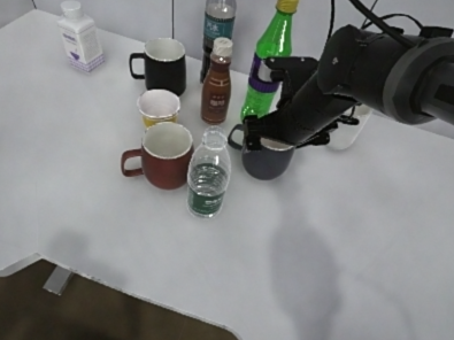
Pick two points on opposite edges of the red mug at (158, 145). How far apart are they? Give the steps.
Actual size ≈ 10.4 cm
Endpoints: (151, 183), (164, 121)
Apparent size = sqrt((164 - 151)^2 + (183 - 121)^2) = 63 px
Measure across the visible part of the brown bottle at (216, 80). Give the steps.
Actual size ≈ 4.8 cm
Endpoints: (204, 80), (230, 82)
Apparent size = sqrt((230 - 204)^2 + (82 - 80)^2) = 26 px
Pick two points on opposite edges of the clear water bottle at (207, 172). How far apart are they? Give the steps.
Actual size ≈ 5.6 cm
Endpoints: (188, 170), (229, 175)
Apparent size = sqrt((229 - 188)^2 + (175 - 170)^2) = 41 px
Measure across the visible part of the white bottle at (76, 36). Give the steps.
Actual size ≈ 7.3 cm
Endpoints: (62, 41), (96, 31)
Apparent size = sqrt((96 - 62)^2 + (41 - 31)^2) = 35 px
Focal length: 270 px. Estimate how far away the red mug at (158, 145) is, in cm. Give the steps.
Depth = focal length * actual size / apparent size = 270 * 10.4 / 63 = 44.6 cm
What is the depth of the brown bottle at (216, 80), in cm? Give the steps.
Depth = focal length * actual size / apparent size = 270 * 4.8 / 26 = 49.8 cm
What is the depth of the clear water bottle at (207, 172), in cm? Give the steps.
Depth = focal length * actual size / apparent size = 270 * 5.6 / 41 = 36.9 cm
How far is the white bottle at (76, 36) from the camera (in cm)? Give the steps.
Depth = focal length * actual size / apparent size = 270 * 7.3 / 35 = 56.3 cm
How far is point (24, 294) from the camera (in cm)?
104.9
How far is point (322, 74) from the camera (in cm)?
27.4
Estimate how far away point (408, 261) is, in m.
0.464
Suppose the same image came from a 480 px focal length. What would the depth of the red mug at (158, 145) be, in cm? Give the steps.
Depth = focal length * actual size / apparent size = 480 * 10.4 / 63 = 79.2 cm
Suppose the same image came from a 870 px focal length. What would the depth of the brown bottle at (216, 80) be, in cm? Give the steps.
Depth = focal length * actual size / apparent size = 870 * 4.8 / 26 = 160.6 cm
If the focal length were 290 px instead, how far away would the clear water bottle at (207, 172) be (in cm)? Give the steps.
Depth = focal length * actual size / apparent size = 290 * 5.6 / 41 = 39.6 cm
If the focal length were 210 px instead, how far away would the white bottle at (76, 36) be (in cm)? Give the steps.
Depth = focal length * actual size / apparent size = 210 * 7.3 / 35 = 43.8 cm
